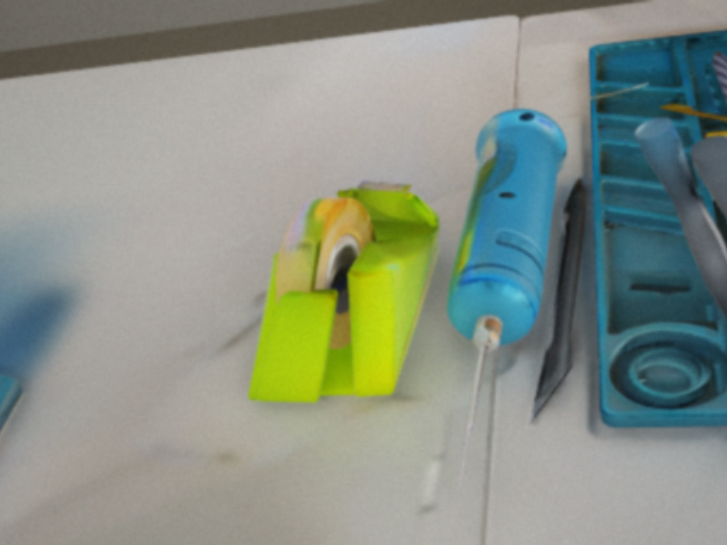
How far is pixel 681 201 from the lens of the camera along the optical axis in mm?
281

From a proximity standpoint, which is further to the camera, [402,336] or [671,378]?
[402,336]

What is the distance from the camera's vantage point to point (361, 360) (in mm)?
365

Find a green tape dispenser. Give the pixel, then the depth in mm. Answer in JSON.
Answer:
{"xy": [366, 278], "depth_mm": 349}

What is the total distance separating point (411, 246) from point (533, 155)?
7.9cm

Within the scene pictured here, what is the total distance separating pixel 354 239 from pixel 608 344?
105 millimetres

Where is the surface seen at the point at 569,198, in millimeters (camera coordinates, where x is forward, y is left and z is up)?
(451, -93, 34)

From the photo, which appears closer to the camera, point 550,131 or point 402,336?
point 402,336

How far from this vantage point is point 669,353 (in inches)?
13.96

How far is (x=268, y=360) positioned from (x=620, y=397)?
5.04 inches

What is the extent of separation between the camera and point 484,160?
1.424 ft

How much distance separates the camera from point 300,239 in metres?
0.363

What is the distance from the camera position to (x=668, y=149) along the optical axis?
0.270m

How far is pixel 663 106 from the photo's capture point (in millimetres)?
495

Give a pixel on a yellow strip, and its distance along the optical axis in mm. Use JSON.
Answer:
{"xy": [669, 108], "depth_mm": 491}

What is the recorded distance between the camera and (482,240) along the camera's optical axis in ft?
1.244

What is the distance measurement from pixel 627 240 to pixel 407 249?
10.1cm

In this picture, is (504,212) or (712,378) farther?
(504,212)

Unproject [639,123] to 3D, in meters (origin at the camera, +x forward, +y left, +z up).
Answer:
(0.488, -0.135, 0.073)
